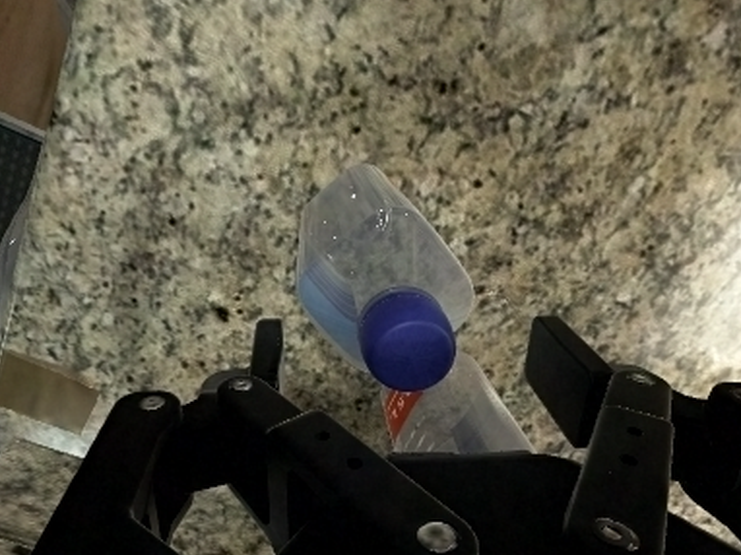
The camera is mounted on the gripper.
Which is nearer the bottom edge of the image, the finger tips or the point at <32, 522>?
the point at <32, 522>

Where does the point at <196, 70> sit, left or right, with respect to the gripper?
left

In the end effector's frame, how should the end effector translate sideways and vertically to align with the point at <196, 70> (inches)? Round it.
left 3 inches; up 3 inches

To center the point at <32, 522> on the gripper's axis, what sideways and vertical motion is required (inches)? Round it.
left 8 inches; down 7 inches

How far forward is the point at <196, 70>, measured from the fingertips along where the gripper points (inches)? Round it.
about 7 inches

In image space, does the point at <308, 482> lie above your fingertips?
no

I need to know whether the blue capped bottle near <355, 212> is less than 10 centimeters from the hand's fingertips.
yes

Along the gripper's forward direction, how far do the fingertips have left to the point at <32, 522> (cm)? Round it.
about 10 centimeters

